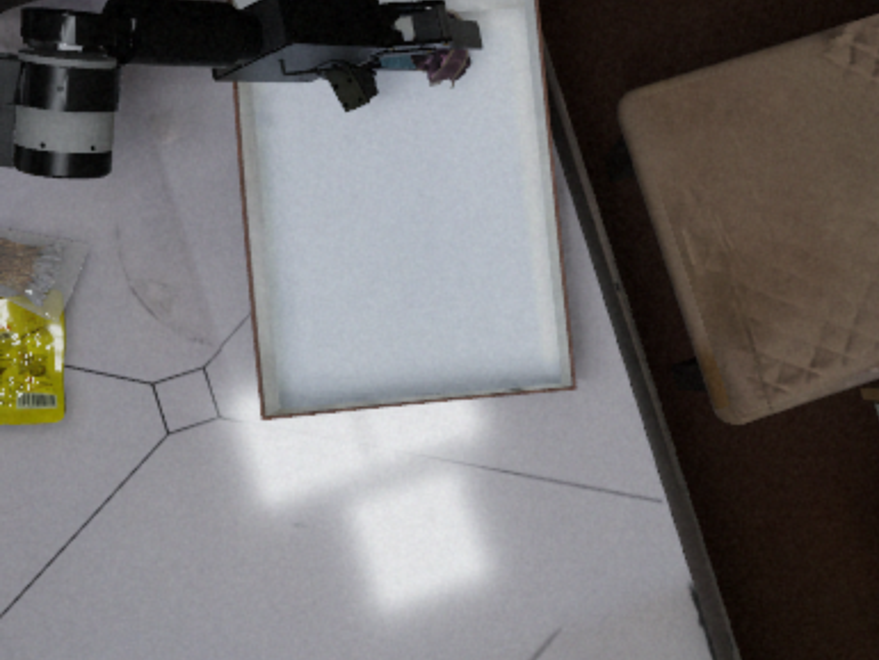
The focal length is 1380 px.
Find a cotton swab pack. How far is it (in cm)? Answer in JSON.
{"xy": [44, 277], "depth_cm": 113.9}
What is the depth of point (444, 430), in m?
1.192
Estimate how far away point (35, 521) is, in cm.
115.2
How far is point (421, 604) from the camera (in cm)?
117.9
